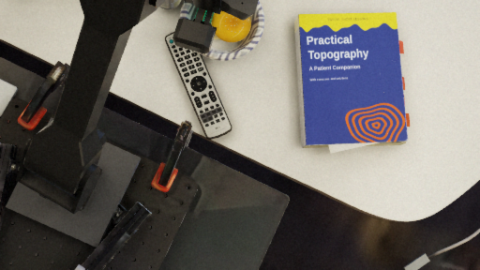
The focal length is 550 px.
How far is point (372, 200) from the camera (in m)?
0.991
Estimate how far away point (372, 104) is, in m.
0.972
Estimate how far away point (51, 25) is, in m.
0.986
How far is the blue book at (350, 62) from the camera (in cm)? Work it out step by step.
Real size ≈ 23.9 cm
Edge pixels: (348, 13), (355, 143)
Apparent size = √((355 - 348)² + (143 - 13)²) = 130 px
Distance from the camera = focal length × real size / apparent size = 550 × 23.9 / 130 = 101.1 cm
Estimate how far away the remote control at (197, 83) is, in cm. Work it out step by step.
Real size ≈ 4.9 cm
Edge pixels: (185, 89), (210, 78)
Apparent size = √((210 - 185)² + (89 - 78)²) = 27 px
Distance from the camera = focal length × real size / apparent size = 550 × 4.9 / 27 = 99.8 cm
